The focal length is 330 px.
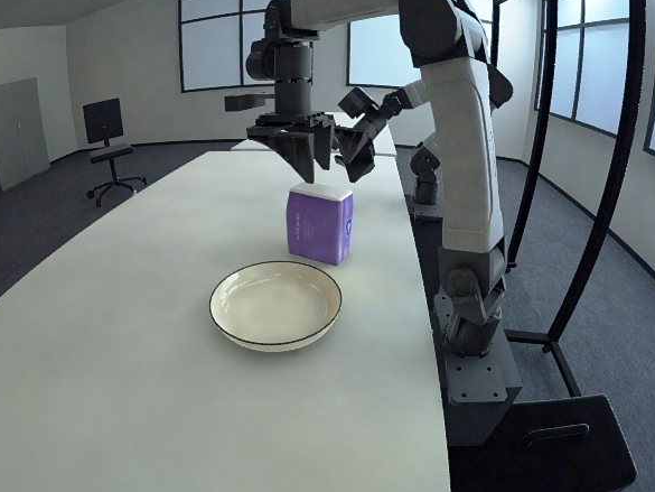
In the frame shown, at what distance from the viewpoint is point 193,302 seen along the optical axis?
0.476 m

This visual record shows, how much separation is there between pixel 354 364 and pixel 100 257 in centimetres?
55.6

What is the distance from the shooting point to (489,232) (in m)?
0.309

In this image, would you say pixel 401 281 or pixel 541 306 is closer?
pixel 401 281

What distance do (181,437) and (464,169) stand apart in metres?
0.397

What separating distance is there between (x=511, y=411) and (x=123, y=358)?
0.611 m

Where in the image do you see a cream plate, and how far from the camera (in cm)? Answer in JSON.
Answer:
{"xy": [274, 296], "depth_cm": 48.3}

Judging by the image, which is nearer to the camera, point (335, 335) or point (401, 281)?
point (335, 335)

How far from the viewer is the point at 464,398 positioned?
1.049 ft

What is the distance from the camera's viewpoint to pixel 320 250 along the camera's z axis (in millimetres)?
566

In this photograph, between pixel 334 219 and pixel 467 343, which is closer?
pixel 467 343

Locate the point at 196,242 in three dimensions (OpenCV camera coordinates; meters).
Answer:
(-0.267, -0.007, 0.638)

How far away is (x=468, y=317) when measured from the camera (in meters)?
0.340

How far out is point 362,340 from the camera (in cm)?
41.9

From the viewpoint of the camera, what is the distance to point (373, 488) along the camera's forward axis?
24.5cm

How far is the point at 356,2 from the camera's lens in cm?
31.1

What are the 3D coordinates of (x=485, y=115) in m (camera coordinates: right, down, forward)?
(0.155, -0.128, 0.283)

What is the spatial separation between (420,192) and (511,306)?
124.7 centimetres
